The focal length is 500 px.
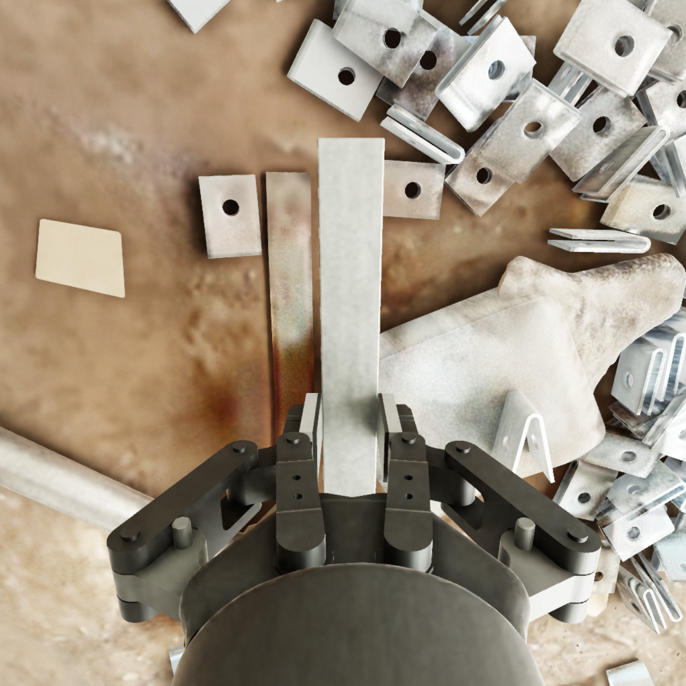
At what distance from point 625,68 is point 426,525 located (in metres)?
0.223

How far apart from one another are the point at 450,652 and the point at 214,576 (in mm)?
66

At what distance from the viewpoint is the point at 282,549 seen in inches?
4.70

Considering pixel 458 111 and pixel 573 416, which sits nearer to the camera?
pixel 458 111

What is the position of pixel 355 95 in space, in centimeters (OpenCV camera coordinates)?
(0.6, -12.4, 25.2)

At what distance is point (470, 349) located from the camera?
0.262 metres

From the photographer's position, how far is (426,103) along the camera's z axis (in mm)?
252

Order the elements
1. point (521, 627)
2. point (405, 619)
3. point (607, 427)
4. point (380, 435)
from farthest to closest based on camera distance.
point (607, 427), point (380, 435), point (521, 627), point (405, 619)

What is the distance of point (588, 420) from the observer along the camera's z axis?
10.95 inches

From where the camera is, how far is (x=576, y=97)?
23.7 centimetres

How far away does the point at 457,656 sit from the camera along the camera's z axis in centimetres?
7.6

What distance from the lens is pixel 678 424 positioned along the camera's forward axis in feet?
0.944

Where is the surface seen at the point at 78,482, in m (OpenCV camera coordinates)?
(-0.149, 0.078, 0.282)

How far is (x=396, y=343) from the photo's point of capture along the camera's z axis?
279 mm

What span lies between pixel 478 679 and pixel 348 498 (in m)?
0.079

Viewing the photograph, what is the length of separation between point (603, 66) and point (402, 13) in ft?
0.308

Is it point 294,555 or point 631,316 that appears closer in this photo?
point 294,555
